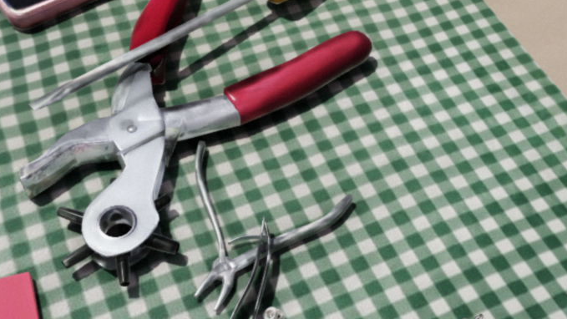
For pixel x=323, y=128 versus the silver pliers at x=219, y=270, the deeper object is pixel x=323, y=128.
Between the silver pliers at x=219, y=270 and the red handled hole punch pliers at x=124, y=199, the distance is 5.8 centimeters.
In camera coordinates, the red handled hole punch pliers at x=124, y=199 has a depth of 33.1 centimeters.
